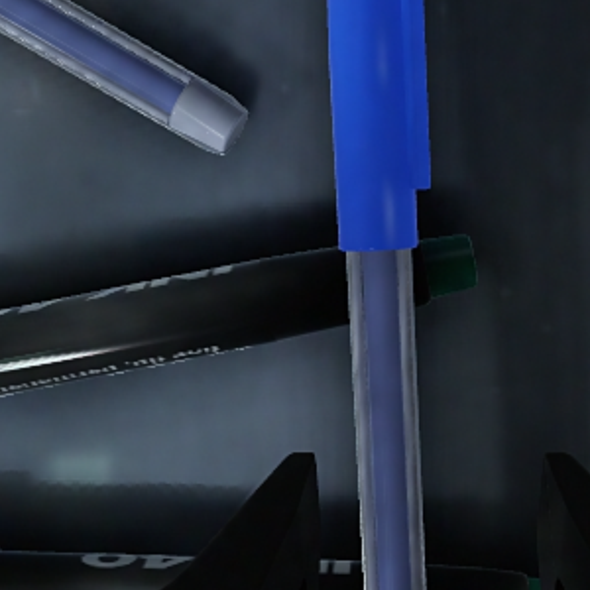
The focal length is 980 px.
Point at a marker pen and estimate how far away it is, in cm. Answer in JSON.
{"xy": [189, 331], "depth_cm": 13.6}
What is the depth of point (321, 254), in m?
0.138
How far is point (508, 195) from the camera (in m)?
0.146
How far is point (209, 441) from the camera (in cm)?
15.1
